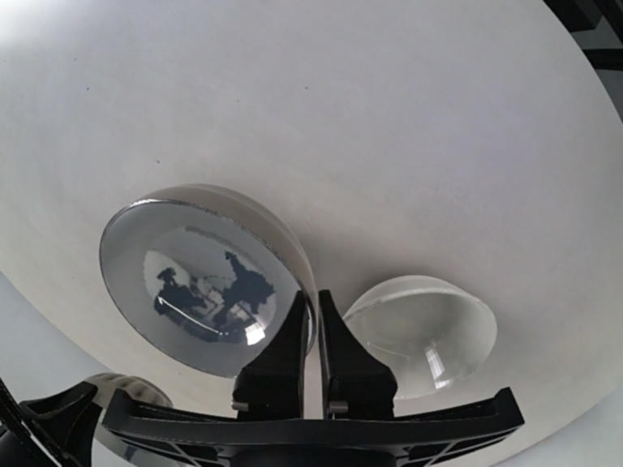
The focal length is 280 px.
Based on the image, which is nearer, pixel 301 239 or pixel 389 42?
pixel 389 42

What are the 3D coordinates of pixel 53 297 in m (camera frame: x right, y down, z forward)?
(-0.413, 0.102, 0.311)

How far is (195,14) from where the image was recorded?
13.6 cm

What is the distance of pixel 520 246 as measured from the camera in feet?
0.616

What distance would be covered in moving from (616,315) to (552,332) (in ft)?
0.461

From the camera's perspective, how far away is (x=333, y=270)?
8.55 inches

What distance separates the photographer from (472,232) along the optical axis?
18.8 cm

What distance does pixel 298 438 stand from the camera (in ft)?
0.195

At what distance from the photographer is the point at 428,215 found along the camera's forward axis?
18.7cm

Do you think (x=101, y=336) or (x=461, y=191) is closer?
(x=461, y=191)

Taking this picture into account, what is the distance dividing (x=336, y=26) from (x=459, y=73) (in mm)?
81

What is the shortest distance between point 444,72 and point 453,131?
3.9 cm

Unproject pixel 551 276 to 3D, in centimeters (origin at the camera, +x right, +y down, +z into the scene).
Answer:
(22.5, 4.0, 19.7)

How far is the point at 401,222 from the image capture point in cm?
19.2

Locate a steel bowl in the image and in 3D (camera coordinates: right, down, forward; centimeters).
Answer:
[241,280], at (-5.3, 3.5, 20.7)

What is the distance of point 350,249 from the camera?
20.7 centimetres

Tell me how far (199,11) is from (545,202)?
11.22 inches

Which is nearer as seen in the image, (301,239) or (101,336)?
(301,239)
